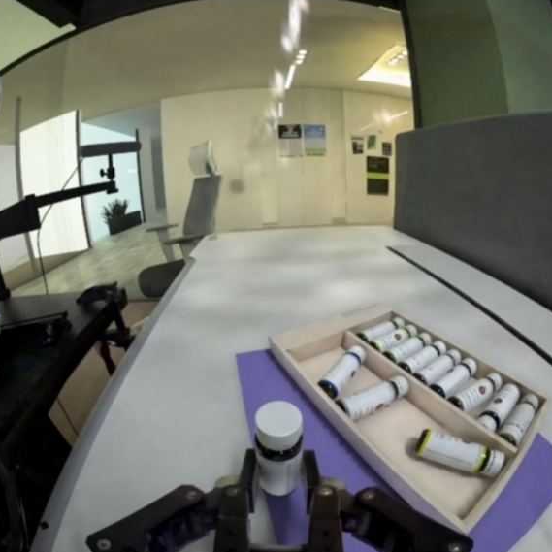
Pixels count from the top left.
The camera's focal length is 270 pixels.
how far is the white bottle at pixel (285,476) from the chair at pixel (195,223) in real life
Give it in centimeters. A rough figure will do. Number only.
174
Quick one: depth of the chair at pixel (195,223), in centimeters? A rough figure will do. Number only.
171
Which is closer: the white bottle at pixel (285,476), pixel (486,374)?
white bottle at pixel (285,476)
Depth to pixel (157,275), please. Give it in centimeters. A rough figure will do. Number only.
150
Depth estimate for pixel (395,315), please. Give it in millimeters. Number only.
356
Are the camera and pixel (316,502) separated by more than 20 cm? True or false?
False
